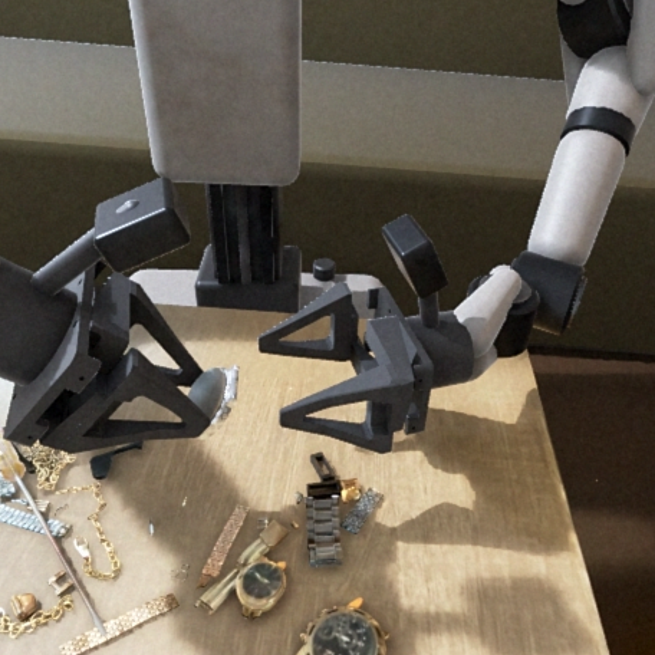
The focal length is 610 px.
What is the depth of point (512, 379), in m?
0.576
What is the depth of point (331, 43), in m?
1.567
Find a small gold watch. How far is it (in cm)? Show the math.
Pixel: (256, 598)
Endpoints: (260, 557), (260, 614)
Span in pixels = 614 - 557 = 57 px
Actual span ≈ 3.6 cm
Depth = focal length · actual span / span in pixels = 610 · 3.6 / 57 = 38.5 cm
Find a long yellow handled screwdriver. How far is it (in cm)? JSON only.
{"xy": [13, 467], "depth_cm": 43.6}
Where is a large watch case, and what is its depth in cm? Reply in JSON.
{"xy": [354, 638], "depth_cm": 36.0}
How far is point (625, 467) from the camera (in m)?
1.061
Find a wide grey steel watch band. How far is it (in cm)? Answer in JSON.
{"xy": [328, 516], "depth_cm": 43.6}
